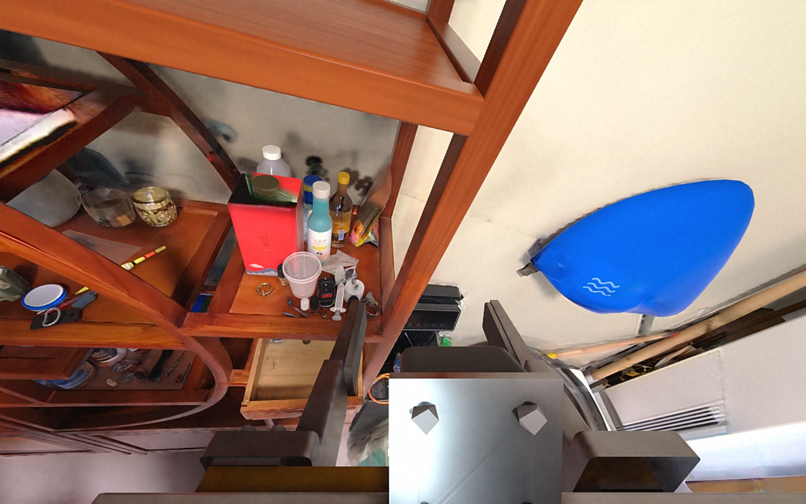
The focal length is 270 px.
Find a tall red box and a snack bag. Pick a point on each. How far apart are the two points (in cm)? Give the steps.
Tall red box: pixel (276, 232), depth: about 43.2 cm
Snack bag: pixel (369, 209), depth: about 54.3 cm
Difference in the image plane: about 14.3 cm
Depth difference = 54.3 - 43.2 = 11.1 cm
Distance = sqrt(difference in the image plane^2 + depth difference^2) = sqrt(14.3^2 + 11.1^2) = 18.1 cm
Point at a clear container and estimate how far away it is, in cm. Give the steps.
Position in the image: (119, 214)
Opposite edges: (99, 189), (118, 227)
Apparent size = sqrt((118 - 99)^2 + (227 - 189)^2) = 42 px
True size: about 8.1 cm
Depth = focal length * true size / apparent size = 270 * 8.1 / 42 = 52.1 cm
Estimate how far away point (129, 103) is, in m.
0.459
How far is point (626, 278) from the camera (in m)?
0.819
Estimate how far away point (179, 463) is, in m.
1.279
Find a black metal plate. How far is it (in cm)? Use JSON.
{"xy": [54, 317], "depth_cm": 42.9}
